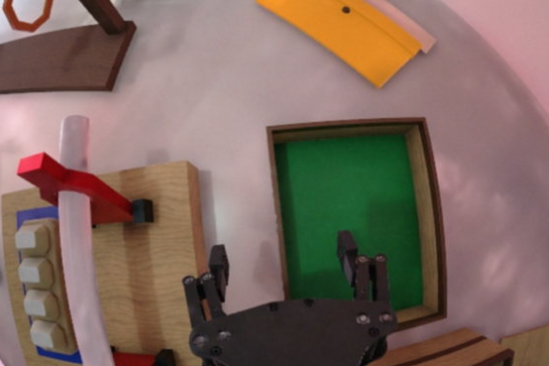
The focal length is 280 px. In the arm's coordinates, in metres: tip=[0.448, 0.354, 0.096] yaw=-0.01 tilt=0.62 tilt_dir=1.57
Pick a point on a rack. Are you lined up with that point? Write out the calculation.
Rack: pixel (57, 64)
Spot straight below the gripper: (281, 247)
Gap right in the image ≈ -0.241 m
Gap up in the image ≈ 0.227 m
Image right, in the arm's axes = (cos(yaw), sin(yaw)) = (cos(-0.01), sin(-0.01)) = (1.000, -0.010)
Image up, in the arm's axes = (-sin(yaw), cos(yaw)) = (0.010, 1.000)
Move = gap right · image right + gap up · image up = -0.241 · (1.000, -0.010) + 0.227 · (0.010, 1.000) = (-0.239, 0.229) m
Target = tip + move = (0.448, 0.354) + (-0.239, 0.229) = (0.209, 0.583) m
Distance to move = √((-0.239)² + 0.229²) = 0.331 m
Lined up (within 0.02 m)? 0.331 ≥ 0.02, so no
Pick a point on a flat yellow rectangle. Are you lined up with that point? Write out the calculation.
Flat yellow rectangle: pixel (365, 48)
Spot straight below the gripper: (281, 247)
Gap right in the image ≈ 0.111 m
Gap up in the image ≈ 0.184 m
Image right, in the arm's axes = (cos(yaw), sin(yaw)) = (cos(-0.01), sin(-0.01)) = (1.000, -0.010)
Image up, in the arm's axes = (-sin(yaw), cos(yaw)) = (0.010, 1.000)
Move = gap right · image right + gap up · image up = 0.111 · (1.000, -0.010) + 0.184 · (0.010, 1.000) = (0.113, 0.183) m
Target = tip + move = (0.448, 0.354) + (0.113, 0.183) = (0.561, 0.537) m
Distance to move = √(0.113² + 0.183²) = 0.215 m
Lined up (within 0.02 m)? 0.215 ≥ 0.02, so no
